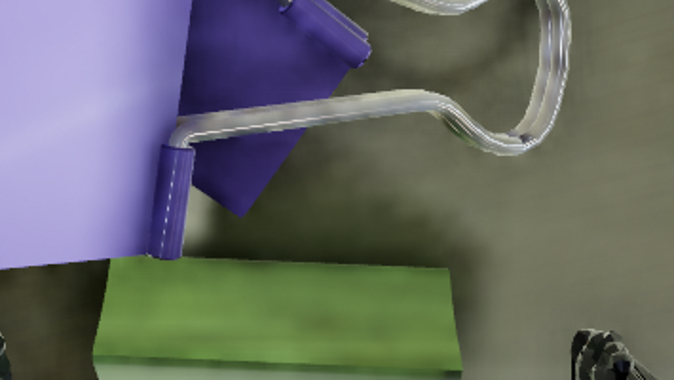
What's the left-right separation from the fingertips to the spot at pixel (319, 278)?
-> 0.003 m right.
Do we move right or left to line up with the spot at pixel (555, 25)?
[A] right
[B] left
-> A
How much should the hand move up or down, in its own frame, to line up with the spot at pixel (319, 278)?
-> 0.006 m up.
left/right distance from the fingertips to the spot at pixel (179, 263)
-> 0.010 m left.
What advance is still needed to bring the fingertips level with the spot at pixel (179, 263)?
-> 0.008 m.
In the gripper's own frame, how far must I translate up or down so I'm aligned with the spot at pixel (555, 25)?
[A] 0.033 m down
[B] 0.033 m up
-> B
